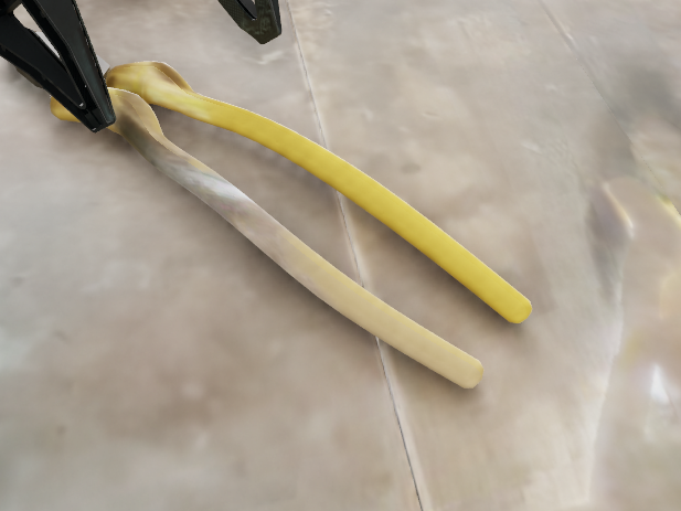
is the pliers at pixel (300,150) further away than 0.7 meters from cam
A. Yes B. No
B
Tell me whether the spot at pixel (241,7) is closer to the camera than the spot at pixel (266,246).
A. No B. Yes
A
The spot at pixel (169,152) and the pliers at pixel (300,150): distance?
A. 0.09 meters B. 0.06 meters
B
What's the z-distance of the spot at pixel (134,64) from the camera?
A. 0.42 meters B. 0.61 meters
A
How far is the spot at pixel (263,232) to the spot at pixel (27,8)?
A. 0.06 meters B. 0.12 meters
B
